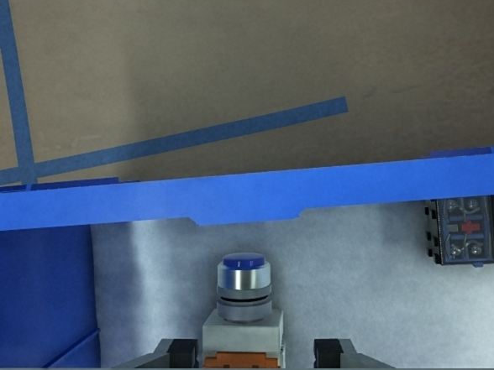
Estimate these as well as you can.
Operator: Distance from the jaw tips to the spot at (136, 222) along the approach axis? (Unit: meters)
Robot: 0.069 metres.
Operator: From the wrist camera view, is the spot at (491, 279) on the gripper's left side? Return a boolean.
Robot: False
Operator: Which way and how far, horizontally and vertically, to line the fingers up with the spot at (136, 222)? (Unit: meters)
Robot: Left: 0.070 metres, then up: 0.046 metres.
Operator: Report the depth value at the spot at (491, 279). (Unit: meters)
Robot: 0.239 metres.
